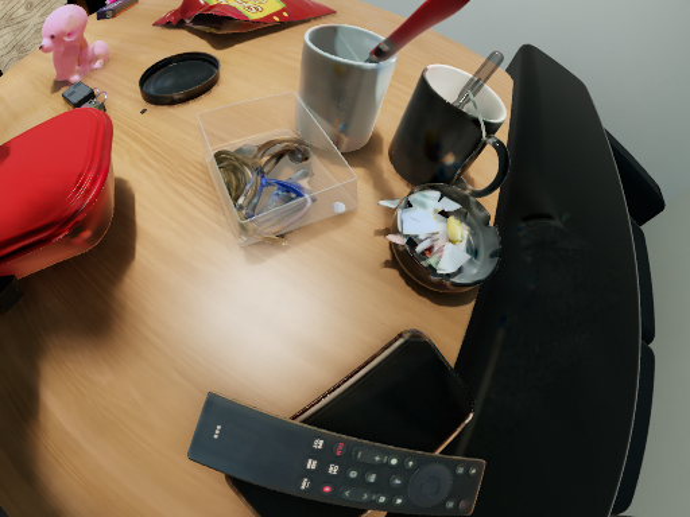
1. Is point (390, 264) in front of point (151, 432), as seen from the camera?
no
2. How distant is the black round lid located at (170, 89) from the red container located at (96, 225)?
207mm
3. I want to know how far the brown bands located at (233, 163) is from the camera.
222mm
